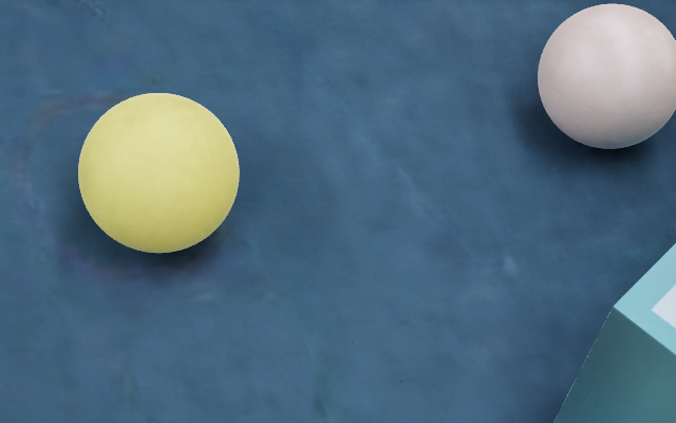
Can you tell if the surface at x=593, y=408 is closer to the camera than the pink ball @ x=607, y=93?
yes
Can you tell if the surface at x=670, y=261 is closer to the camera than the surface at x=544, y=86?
yes
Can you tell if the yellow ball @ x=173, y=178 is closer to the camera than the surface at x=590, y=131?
yes
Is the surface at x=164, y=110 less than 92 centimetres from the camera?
yes
